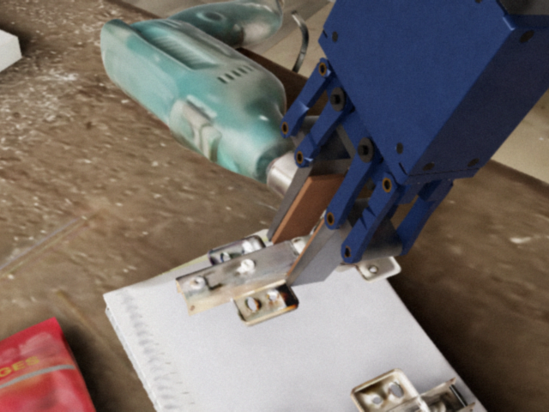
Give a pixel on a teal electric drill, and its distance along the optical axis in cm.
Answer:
(200,98), 56.4 cm

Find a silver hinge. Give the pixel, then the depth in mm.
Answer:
(268,267), 412 mm

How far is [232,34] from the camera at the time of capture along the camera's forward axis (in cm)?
68.3

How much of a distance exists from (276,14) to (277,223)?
0.364 m

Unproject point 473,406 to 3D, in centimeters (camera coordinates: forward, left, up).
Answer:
(40.8, -10.0, -10.0)

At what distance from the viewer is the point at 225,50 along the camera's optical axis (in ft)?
1.975

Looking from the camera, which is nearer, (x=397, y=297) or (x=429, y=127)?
(x=429, y=127)

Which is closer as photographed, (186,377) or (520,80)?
(520,80)

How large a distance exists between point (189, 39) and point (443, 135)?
13.81 inches

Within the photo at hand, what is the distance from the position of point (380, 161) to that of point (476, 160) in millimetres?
42

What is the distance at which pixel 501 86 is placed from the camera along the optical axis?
28.2 cm

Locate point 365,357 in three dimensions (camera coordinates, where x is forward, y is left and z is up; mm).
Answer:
(447, -50, -83)

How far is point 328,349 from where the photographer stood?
0.448 meters

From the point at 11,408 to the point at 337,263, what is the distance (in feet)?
0.592

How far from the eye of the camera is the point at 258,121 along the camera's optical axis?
55.1 centimetres

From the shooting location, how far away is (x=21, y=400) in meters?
0.421

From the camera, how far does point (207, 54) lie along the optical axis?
0.594m

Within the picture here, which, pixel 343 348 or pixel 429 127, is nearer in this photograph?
pixel 429 127

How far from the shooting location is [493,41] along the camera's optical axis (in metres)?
0.264
